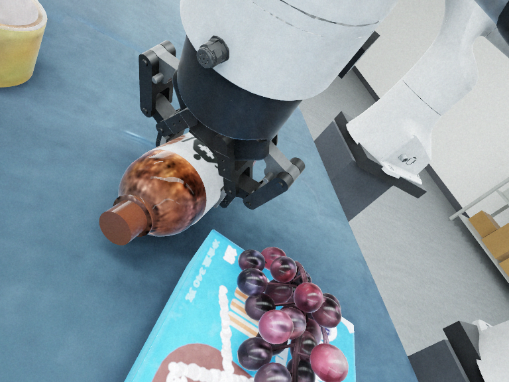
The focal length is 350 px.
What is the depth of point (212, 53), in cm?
14.0
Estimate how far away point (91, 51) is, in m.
0.398
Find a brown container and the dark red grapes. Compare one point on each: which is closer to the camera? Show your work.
Brown container: at (163, 177), depth ≈ 24.0 cm
Dark red grapes: at (332, 363), depth ≈ 16.6 cm
Depths: 16.6 < 24.0
Closer: dark red grapes
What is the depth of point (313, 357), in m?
0.172
